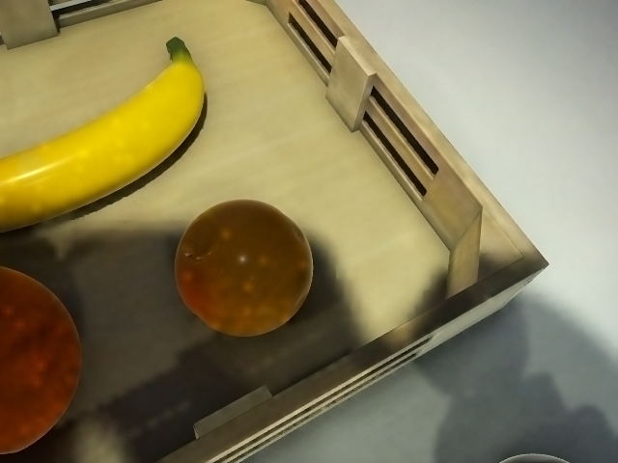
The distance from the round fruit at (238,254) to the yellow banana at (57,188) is 100 mm.
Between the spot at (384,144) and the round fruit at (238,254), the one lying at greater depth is the spot at (384,144).
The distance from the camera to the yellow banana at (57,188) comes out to 275 mm.
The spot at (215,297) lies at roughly 241 mm from the camera.
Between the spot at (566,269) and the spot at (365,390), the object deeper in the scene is the spot at (566,269).
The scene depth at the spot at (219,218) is 248 mm.
